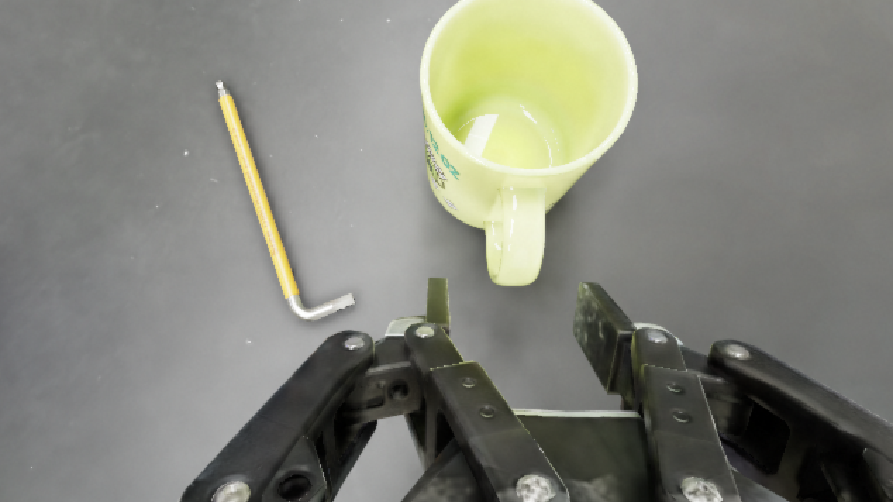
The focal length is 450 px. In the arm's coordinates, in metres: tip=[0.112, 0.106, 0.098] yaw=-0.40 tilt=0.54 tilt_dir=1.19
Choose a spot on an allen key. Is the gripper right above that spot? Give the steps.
Allen key: pixel (278, 251)
Where the gripper would land: (485, 313)
Gap right in the picture ≈ -0.116 m
Gap up in the picture ≈ 0.031 m
Picture right, in the arm's axes = (cos(yaw), sin(yaw)) = (cos(-0.40), sin(-0.40)) = (0.921, -0.389)
Picture up, in the arm's axes = (-sin(yaw), cos(yaw)) = (0.389, 0.921)
Move = gap right × picture right + gap up × picture up = -0.116 × (0.921, -0.389) + 0.031 × (0.389, 0.921) = (-0.095, 0.074) m
Goal = tip + move = (0.112, 0.106) + (-0.095, 0.074) = (0.017, 0.180) m
Length of the move = √((-0.095)² + 0.074²) = 0.120 m
Lined up (within 0.02 m)? 0.120 ≥ 0.02, so no
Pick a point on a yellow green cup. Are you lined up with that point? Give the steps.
Yellow green cup: pixel (566, 82)
Where the gripper would land: (485, 313)
Gap right in the picture ≈ 0.037 m
Gap up in the picture ≈ 0.115 m
Picture right, in the arm's axes = (cos(yaw), sin(yaw)) = (cos(-0.40), sin(-0.40)) = (0.921, -0.389)
Picture up, in the arm's axes = (-sin(yaw), cos(yaw)) = (0.389, 0.921)
Move = gap right × picture right + gap up × picture up = 0.037 × (0.921, -0.389) + 0.115 × (0.389, 0.921) = (0.079, 0.092) m
Goal = tip + move = (0.112, 0.106) + (0.079, 0.092) = (0.191, 0.198) m
Length of the move = √(0.079² + 0.092²) = 0.121 m
Lined up (within 0.02 m)? 0.121 ≥ 0.02, so no
